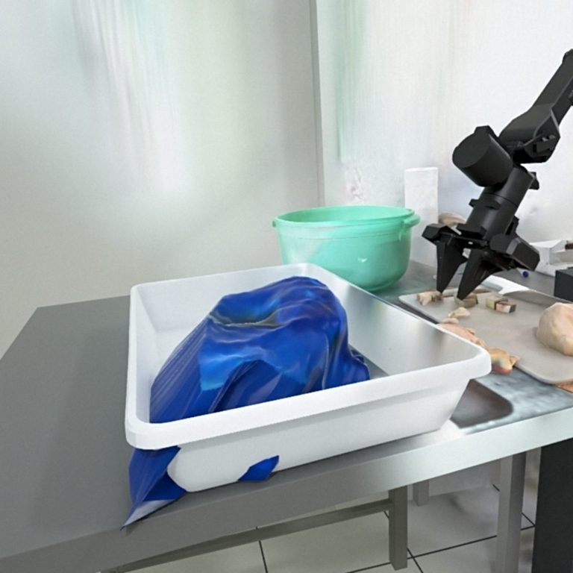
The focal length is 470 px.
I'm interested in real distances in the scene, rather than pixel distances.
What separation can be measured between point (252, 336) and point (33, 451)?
0.237 m

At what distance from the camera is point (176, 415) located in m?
0.359

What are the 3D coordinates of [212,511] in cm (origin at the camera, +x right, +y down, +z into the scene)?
(-5.8, 17.5, 36.6)

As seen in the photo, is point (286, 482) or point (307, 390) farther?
point (307, 390)

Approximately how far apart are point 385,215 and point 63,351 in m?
0.704

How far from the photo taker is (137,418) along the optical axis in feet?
1.116

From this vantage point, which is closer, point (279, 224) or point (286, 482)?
point (286, 482)

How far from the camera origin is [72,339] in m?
0.753

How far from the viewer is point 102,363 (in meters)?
0.648

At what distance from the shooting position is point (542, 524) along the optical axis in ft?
3.586

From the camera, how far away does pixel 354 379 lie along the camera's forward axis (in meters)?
0.483

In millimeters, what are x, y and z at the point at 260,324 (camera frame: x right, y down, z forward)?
(-27, 38, 474)

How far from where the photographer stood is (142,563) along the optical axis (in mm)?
1093

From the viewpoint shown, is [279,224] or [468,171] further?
[279,224]

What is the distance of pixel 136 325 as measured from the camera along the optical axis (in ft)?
1.826

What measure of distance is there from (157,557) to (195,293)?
28.28 inches

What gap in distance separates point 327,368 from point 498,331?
0.318 metres

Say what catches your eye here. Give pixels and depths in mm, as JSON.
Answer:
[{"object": "knife", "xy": [511, 287], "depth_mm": 819}]
